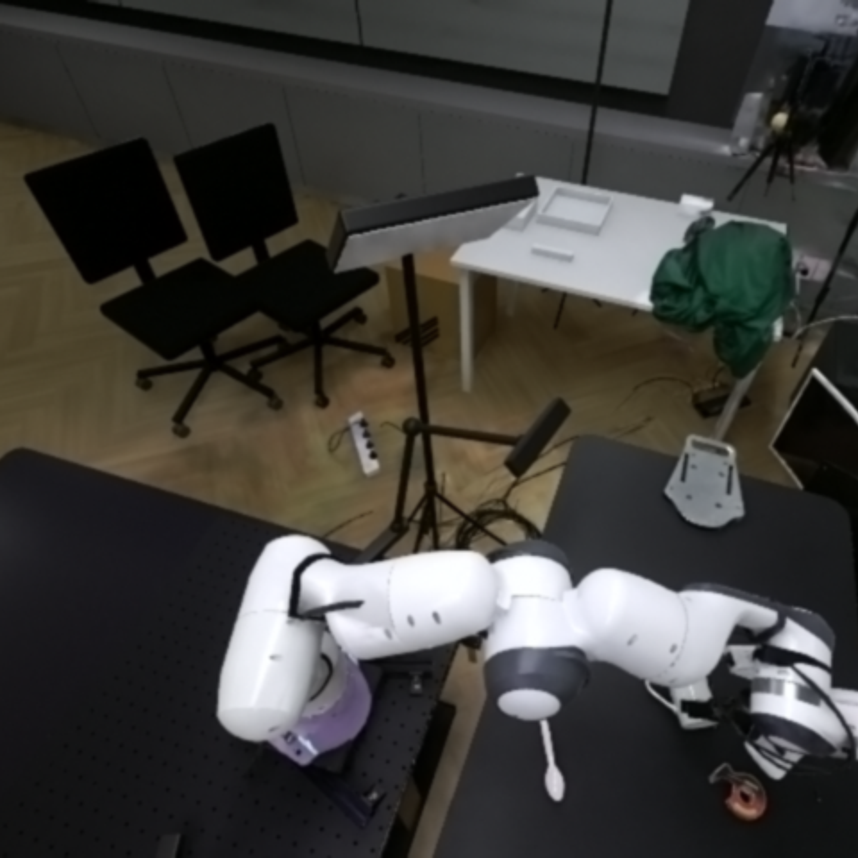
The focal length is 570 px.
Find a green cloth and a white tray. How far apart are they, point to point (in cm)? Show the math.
Green cloth: at (742, 290), depth ≈ 185.9 cm
White tray: at (556, 208), depth ≈ 241.8 cm
Offset in the image plane ≈ 73.5 cm
Depth offset = 241.8 - 185.9 = 55.9 cm
Distance = sqrt(offset in the image plane^2 + depth offset^2) = sqrt(73.5^2 + 55.9^2) = 92.3 cm
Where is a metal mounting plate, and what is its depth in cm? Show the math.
Location: (689, 503)
Edges: (674, 470), (741, 498)
Span in the image = sqrt((741 - 674)^2 + (498 - 470)^2) = 73 px
Real span ≈ 17.0 cm
Distance from the camera = focal length * real span / span in the image = 570 * 17.0 / 73 = 132.7 cm
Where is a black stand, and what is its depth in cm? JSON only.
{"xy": [487, 201], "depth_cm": 93.1}
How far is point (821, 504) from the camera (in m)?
1.41
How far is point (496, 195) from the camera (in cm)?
93.6
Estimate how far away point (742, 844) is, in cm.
94.1
